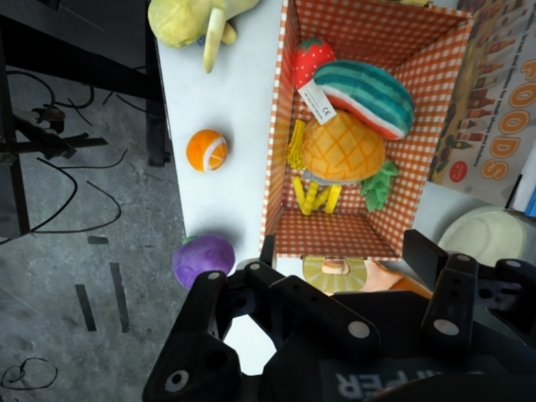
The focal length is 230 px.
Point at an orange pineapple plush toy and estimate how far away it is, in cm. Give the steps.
Pixel: (349, 156)
Opposite edges: (318, 176), (361, 122)
Span in pixels = √((361 - 318)² + (176 - 122)²) = 69 px
Actual span ≈ 7.4 cm
Distance = focal length × actual span / span in pixels = 230 × 7.4 / 69 = 24.7 cm
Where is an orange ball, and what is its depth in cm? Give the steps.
Pixel: (214, 145)
Opposite edges: (206, 129), (206, 172)
Span in pixels = 172 - 129 = 43 px
Actual span ≈ 5.2 cm
Distance = focal length × actual span / span in pixels = 230 × 5.2 / 43 = 27.8 cm
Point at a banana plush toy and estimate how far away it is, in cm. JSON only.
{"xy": [177, 5], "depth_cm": 23.4}
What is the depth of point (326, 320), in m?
0.07
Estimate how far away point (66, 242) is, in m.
1.25
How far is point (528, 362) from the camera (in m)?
0.06
